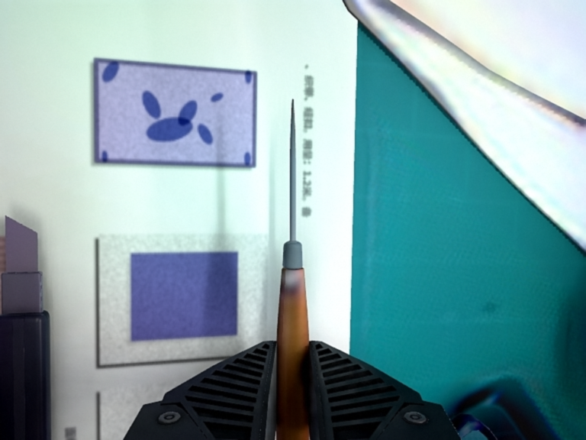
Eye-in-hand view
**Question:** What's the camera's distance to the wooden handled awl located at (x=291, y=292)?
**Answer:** about 139 millimeters

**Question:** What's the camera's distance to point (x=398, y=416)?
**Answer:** about 98 millimeters

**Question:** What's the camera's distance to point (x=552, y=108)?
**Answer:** about 190 millimeters

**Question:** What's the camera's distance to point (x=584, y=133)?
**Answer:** about 195 millimeters

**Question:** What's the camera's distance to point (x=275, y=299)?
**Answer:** about 166 millimeters

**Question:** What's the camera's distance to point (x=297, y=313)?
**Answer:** about 139 millimeters

